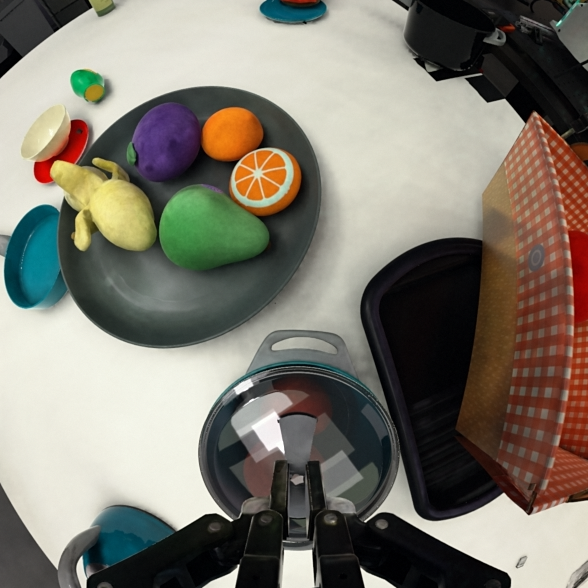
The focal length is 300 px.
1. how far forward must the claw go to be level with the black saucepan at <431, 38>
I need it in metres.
about 0.138 metres
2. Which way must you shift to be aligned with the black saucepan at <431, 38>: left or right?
right
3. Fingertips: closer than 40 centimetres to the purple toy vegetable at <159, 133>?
yep
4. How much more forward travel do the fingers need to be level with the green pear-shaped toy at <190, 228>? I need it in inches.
about 2.6 inches
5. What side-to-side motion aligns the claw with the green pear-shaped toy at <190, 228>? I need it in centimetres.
left: 7.0 centimetres
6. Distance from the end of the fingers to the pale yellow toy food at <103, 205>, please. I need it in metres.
about 0.228 metres
